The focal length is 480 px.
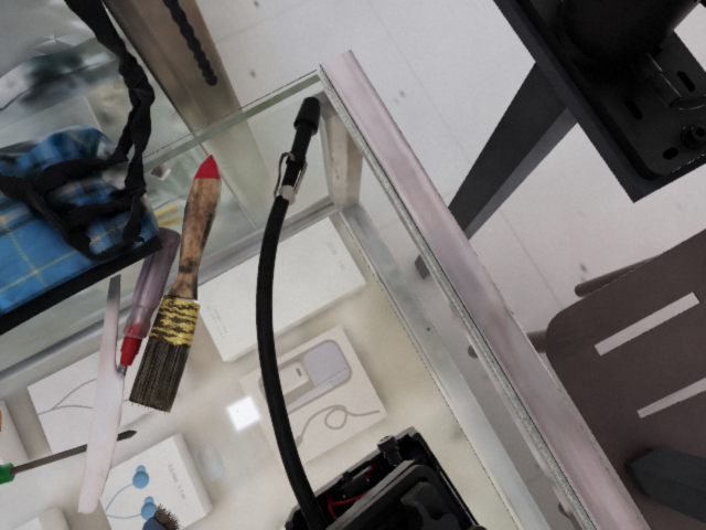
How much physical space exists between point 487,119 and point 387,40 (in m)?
0.311

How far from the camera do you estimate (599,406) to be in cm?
57.7

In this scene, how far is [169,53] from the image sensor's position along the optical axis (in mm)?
279

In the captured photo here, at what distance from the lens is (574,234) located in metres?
1.073

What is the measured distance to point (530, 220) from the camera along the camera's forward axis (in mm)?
1080

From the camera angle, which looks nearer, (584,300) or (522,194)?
(584,300)

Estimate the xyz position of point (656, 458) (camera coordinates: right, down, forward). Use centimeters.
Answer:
(33.3, 21.2, 52.8)

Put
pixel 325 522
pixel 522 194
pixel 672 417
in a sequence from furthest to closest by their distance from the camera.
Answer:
pixel 522 194 → pixel 672 417 → pixel 325 522

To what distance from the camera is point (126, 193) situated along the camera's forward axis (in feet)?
0.894

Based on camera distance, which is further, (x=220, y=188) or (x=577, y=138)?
(x=577, y=138)

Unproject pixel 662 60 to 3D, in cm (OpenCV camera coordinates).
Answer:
(19.5, -12.9, 30.4)

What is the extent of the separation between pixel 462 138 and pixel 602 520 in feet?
3.151

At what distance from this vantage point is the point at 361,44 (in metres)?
1.170

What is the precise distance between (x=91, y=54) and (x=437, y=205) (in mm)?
297

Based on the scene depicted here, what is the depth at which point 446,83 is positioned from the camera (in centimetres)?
115.0

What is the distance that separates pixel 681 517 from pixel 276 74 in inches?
43.57

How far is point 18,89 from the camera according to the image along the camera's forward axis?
14.69 inches
